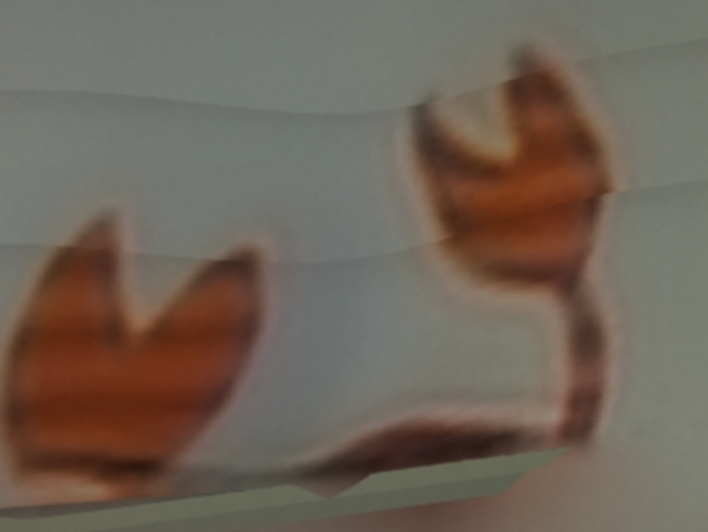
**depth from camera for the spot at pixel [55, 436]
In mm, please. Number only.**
703

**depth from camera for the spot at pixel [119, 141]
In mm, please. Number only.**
692

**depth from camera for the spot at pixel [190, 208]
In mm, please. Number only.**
697

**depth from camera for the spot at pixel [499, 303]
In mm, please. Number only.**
727

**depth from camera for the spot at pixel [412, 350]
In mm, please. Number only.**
721

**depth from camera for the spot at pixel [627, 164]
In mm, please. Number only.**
729

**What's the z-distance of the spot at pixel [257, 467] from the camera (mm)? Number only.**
715

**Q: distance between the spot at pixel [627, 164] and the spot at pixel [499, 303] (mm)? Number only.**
31

